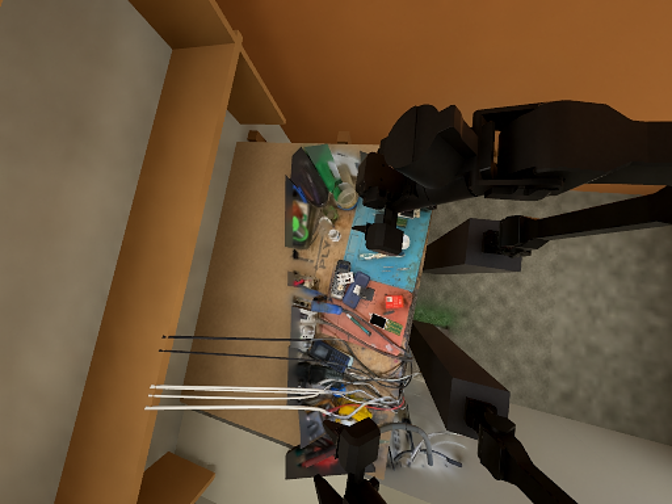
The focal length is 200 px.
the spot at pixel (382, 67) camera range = 69.8 cm.
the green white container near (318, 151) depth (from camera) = 69.1 cm.
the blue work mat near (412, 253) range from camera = 61.9 cm.
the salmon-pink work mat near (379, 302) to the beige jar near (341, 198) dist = 34.5 cm.
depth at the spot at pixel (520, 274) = 124.0 cm.
